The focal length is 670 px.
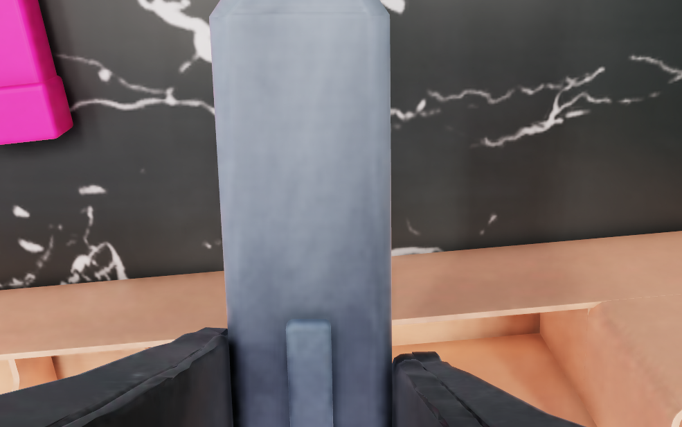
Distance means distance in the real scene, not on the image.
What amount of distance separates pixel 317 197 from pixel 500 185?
0.143 m

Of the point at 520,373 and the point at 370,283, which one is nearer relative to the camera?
the point at 370,283

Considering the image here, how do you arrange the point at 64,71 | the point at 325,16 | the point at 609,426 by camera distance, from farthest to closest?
the point at 64,71, the point at 609,426, the point at 325,16

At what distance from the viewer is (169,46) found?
7.78 inches

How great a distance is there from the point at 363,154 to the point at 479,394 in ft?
0.104

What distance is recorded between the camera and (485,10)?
19.8 centimetres

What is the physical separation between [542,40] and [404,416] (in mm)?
150

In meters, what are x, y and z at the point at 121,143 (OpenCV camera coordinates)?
(-0.067, -0.022, 0.207)

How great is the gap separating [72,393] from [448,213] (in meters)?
0.175

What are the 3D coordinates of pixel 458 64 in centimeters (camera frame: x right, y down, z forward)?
(3.5, -4.5, 20.3)

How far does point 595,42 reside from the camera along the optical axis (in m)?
0.203

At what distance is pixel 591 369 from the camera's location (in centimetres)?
18.8

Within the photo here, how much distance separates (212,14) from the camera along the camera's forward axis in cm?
8.0

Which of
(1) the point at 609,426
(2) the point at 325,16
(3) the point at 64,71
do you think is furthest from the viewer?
(3) the point at 64,71

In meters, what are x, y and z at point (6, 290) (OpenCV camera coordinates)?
(-0.109, 0.025, 0.220)

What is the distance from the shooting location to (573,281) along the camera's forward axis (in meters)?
0.198

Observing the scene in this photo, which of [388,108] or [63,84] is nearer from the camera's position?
[388,108]

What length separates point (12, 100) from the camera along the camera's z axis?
0.186m

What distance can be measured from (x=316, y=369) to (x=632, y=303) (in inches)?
4.89

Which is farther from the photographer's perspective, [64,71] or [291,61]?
[64,71]

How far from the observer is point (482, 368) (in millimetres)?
217

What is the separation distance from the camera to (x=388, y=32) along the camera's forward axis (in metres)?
0.082

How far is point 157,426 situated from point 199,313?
5.40 inches
